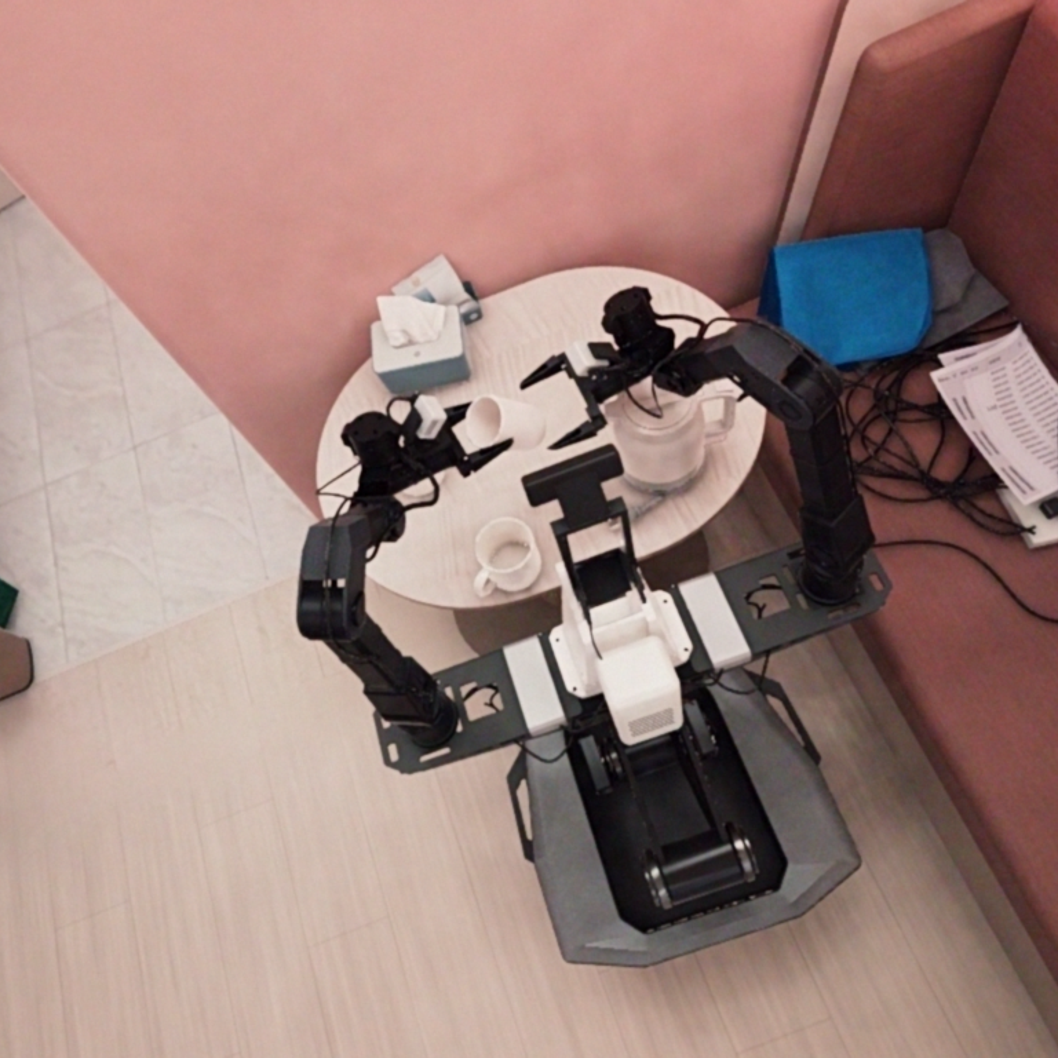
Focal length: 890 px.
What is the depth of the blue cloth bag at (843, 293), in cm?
178.0
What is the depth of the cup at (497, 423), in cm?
127.0
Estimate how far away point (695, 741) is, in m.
1.84
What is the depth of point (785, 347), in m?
1.02
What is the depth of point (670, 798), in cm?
182.9
